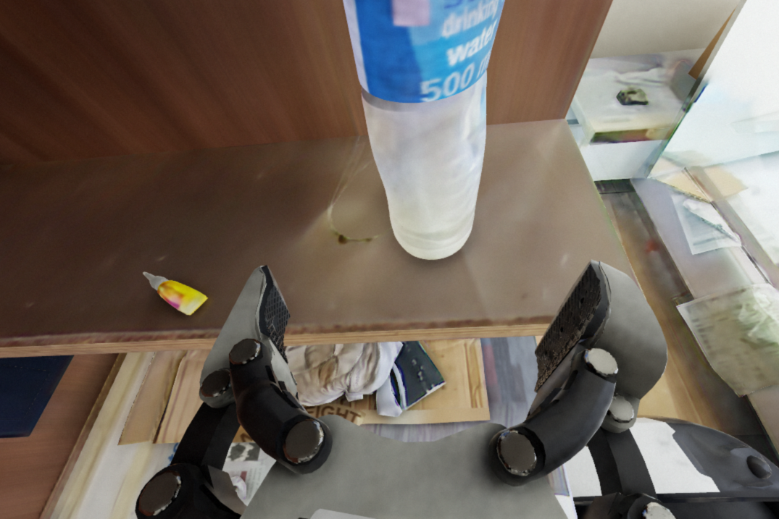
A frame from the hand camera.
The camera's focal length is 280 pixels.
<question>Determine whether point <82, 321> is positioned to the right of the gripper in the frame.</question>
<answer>No.</answer>
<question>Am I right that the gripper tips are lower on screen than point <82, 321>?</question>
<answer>No.</answer>
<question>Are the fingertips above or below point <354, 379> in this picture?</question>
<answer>Above.</answer>
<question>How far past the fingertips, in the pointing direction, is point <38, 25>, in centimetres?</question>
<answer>15</answer>
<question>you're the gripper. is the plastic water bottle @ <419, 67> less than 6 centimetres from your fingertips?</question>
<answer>No.</answer>
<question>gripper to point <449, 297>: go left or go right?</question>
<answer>right</answer>
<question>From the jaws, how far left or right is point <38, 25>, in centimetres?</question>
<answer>28 left</answer>
